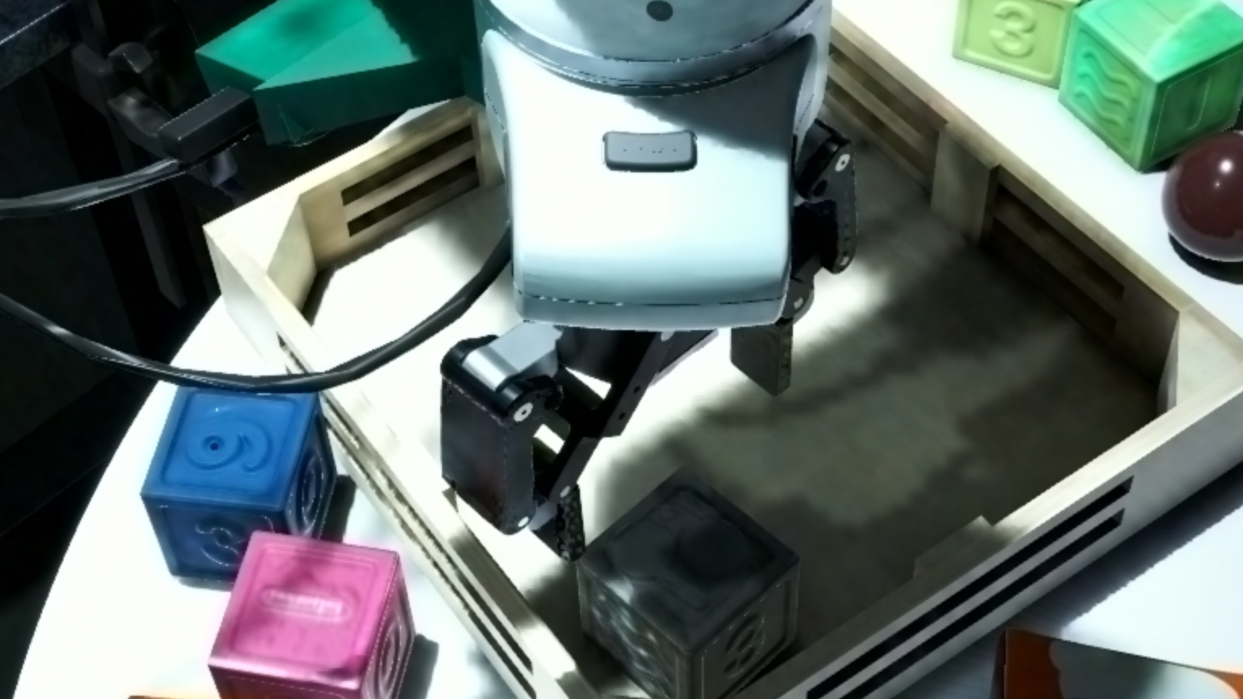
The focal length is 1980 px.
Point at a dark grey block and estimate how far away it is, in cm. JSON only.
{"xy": [676, 612], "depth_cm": 64.6}
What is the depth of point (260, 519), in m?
0.702
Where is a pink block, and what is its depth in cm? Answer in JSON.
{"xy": [303, 621], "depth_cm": 66.3}
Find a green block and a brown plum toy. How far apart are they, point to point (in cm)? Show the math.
Green block: at (1156, 59), depth ≈ 80.3 cm
Brown plum toy: at (1217, 197), depth ≈ 76.9 cm
Difference across the image ≈ 5.9 cm
Depth difference = 80.3 − 76.9 = 3.4 cm
Distance = √(difference across the image² + depth difference²) = √(5.9² + 3.4²) = 6.8 cm
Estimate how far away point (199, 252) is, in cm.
108.7
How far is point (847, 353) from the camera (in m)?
0.776
